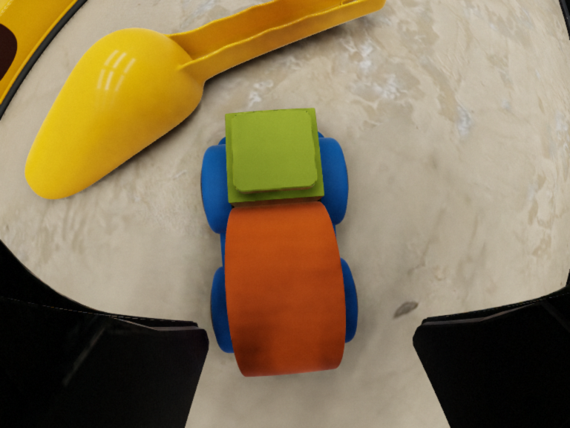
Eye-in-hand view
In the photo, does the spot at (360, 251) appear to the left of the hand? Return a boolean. False
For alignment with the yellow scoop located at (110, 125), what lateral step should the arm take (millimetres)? Left: 83 millimetres.
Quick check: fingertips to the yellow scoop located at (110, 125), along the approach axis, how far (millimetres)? Approximately 27 millimetres.
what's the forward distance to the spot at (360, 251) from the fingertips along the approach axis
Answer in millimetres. Approximately 39 millimetres.
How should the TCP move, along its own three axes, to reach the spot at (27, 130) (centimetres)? Left: 18.0 centimetres; up: 7.9 centimetres; forward: 6.0 centimetres.
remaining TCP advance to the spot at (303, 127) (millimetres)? Approximately 16 millimetres.
